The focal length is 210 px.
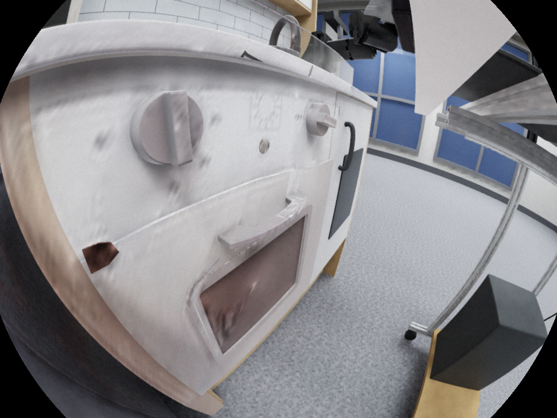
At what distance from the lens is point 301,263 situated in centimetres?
34.7

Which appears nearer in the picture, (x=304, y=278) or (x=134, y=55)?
(x=134, y=55)

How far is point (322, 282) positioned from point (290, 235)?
54.1cm

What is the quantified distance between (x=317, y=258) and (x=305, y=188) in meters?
0.235

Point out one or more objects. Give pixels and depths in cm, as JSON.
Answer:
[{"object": "oven knob", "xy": [180, 128], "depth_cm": 8.4}, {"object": "toy oven door", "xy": [189, 307], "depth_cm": 15.1}]

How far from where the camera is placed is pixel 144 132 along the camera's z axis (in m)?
0.078

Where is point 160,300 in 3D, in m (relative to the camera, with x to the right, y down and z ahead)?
(-0.088, 0.068, 0.125)

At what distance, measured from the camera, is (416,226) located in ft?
3.720

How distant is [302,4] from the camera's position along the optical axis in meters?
0.381

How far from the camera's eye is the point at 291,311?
620 millimetres

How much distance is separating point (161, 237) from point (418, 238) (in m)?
1.282

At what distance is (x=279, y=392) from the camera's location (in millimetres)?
375

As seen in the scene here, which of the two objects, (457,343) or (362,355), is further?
(362,355)

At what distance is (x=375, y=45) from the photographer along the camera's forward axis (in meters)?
0.277

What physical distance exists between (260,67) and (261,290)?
10.15 inches

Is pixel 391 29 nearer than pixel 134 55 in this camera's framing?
No

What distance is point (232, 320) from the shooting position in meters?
0.226

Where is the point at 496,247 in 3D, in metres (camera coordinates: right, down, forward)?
(0.488, 0.086, 0.264)
